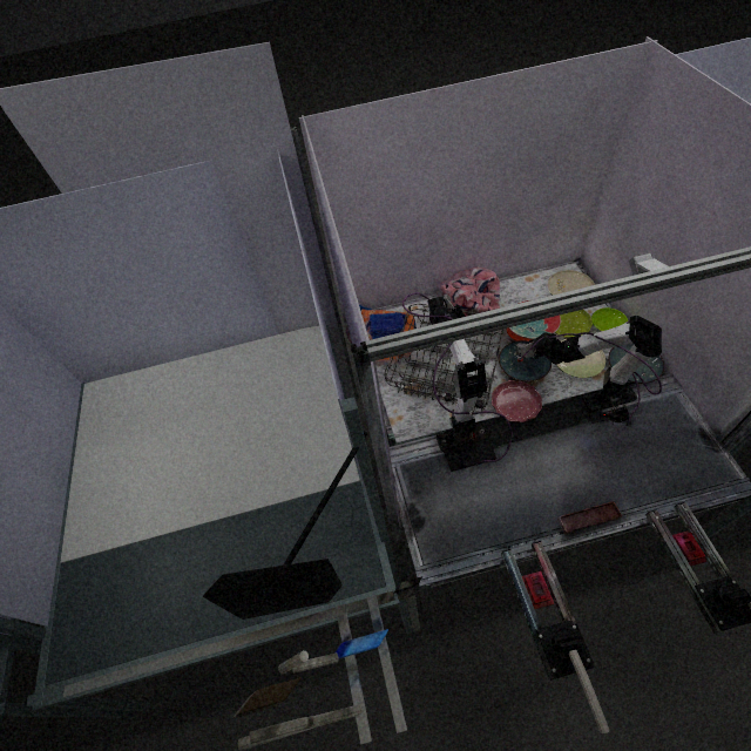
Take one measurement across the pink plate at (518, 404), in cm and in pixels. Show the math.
Actual size ≈ 19.5 cm
Opposite edges: (491, 401), (541, 401)
Size in the image = 541 - 491 = 50 px
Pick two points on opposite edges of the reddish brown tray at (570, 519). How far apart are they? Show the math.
Actual size ≈ 20.6 cm
Opposite edges: (561, 526), (618, 509)
Size in the image = √((618 - 561)² + (526 - 509)²) = 59 px
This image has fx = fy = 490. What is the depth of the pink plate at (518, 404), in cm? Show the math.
Distance from the camera = focal length × actual size / size in the image = 490 × 19.5 / 50 = 191.1 cm
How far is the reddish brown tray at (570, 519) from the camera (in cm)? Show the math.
Distance from the camera = focal length × actual size / size in the image = 490 × 20.6 / 59 = 171.1 cm
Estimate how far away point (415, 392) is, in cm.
205.6
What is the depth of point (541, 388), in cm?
200.7
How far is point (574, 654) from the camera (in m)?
1.37
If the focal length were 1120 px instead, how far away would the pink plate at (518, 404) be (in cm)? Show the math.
Distance from the camera = focal length × actual size / size in the image = 1120 × 19.5 / 50 = 436.8 cm
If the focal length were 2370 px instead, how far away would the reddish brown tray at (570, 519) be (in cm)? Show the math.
Distance from the camera = focal length × actual size / size in the image = 2370 × 20.6 / 59 = 827.5 cm
